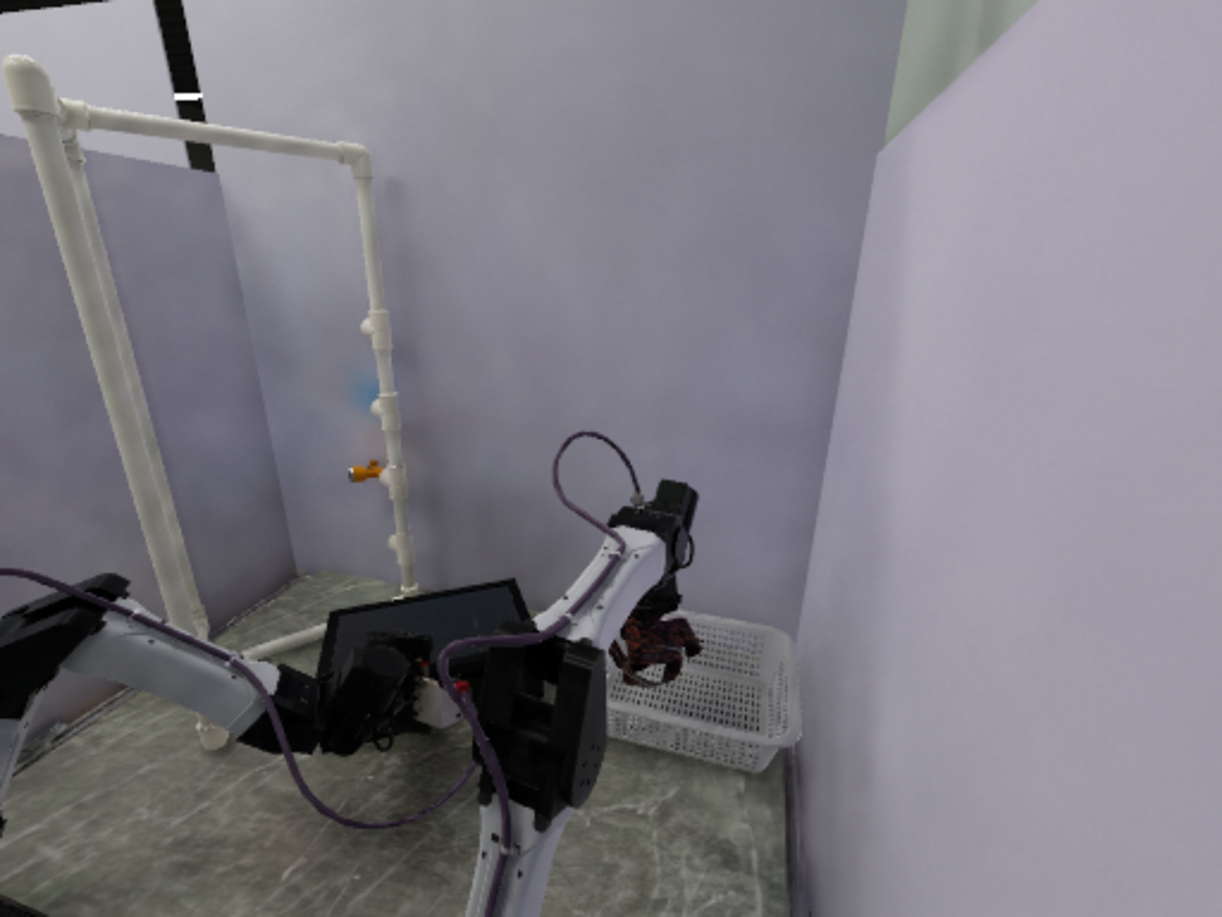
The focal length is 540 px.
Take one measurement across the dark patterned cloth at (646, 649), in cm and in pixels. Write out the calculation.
Real span ≈ 13.8 cm
Opposite edges: (618, 668), (689, 623)
Span in the image = √((689 - 618)² + (668 - 623)²) = 84 px
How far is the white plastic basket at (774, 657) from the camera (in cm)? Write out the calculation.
Real span ≈ 25.0 cm
Opposite edges: (692, 756), (718, 616)
Span in the image = √((718 - 692)² + (756 - 616)²) = 142 px
Distance from the camera = focal length · real span / span in the image = 540 · 25.0 / 142 = 95.1 cm
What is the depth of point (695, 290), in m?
0.88
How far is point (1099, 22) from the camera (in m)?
0.27
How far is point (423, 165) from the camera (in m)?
0.94
